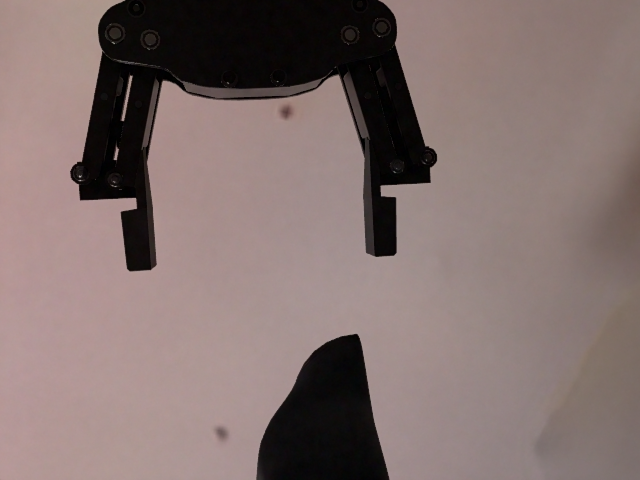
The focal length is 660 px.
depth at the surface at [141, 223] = 20.5cm
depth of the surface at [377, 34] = 20.5cm
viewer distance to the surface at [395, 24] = 20.6cm
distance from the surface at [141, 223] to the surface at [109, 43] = 5.4cm
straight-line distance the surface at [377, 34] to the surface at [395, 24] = 0.7cm
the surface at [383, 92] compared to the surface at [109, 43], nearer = The surface at [109, 43]
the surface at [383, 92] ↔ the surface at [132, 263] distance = 10.0cm
